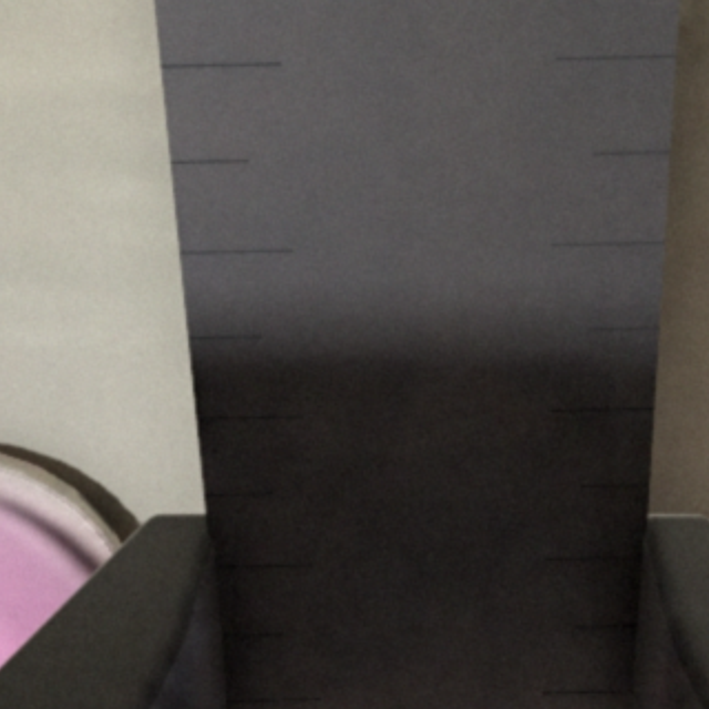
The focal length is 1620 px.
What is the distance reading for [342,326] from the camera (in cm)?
8.8

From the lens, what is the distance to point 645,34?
0.08m

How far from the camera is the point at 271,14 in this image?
79 mm

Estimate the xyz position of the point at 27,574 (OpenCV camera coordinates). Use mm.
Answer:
(-27, 18, 133)

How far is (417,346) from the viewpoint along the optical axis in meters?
0.09

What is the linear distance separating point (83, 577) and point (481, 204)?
0.06 m

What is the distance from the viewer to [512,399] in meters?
0.09

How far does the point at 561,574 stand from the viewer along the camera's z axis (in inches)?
3.74

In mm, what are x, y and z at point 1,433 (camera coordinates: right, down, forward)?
(-28, 6, 131)

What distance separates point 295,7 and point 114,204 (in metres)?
0.04

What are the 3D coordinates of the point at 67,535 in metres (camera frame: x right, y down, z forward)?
(-0.023, 0.015, 0.131)

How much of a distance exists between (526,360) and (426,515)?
12 millimetres

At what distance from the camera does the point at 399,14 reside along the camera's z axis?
3.12 inches

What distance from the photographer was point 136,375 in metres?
0.13

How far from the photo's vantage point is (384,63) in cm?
8.0
